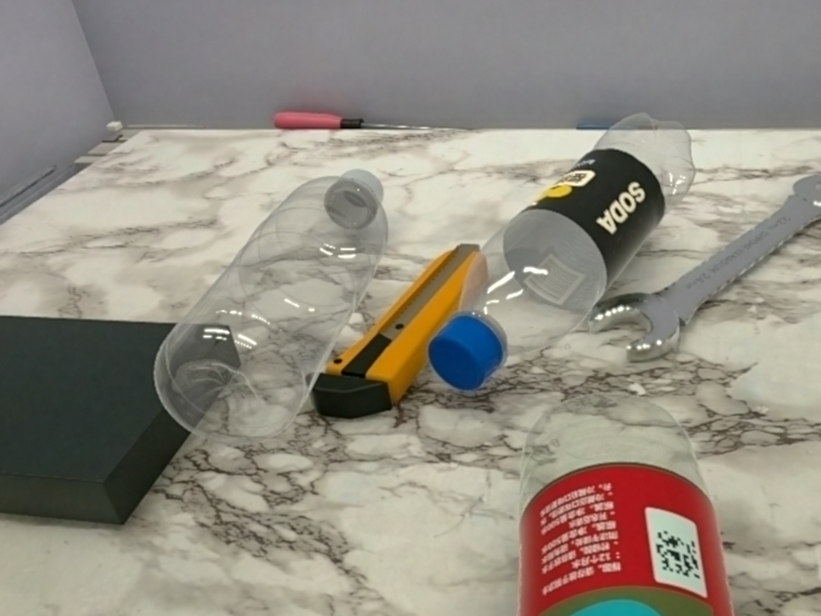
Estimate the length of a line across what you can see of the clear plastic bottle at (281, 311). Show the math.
True span ≈ 6.0 cm
Edge pixels: (228, 267), (330, 352)
Apparent span = sqrt((330 - 228)^2 + (352 - 267)^2) = 133 px
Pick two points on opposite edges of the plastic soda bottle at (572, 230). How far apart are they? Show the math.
True span ≈ 5.7 cm
Edge pixels: (538, 197), (618, 275)
Apparent span = sqrt((618 - 538)^2 + (275 - 197)^2) = 112 px
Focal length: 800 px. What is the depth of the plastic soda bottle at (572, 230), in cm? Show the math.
Distance from the camera = focal length * true span / apparent span = 800 * 5.7 / 112 = 40.7 cm
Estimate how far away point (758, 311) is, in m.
0.41
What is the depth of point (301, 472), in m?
0.34
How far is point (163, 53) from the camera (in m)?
0.72
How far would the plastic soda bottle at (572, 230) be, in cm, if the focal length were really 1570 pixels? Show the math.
Distance from the camera = focal length * true span / apparent span = 1570 * 5.7 / 112 = 79.9 cm
